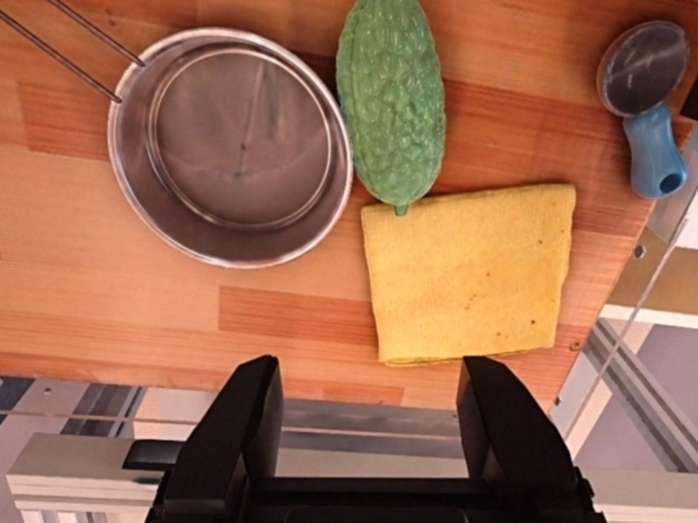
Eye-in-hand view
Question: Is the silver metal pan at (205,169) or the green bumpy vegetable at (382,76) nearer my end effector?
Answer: The nearer one: the green bumpy vegetable.

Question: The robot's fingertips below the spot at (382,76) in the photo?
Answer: Yes.

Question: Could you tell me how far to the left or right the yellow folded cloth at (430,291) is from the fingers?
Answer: For the yellow folded cloth at (430,291): 3.4 cm right.

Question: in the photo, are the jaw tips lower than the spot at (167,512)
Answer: No.

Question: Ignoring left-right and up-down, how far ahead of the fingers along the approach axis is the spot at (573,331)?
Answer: 12.1 cm forward.

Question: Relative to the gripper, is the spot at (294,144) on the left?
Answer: Yes.

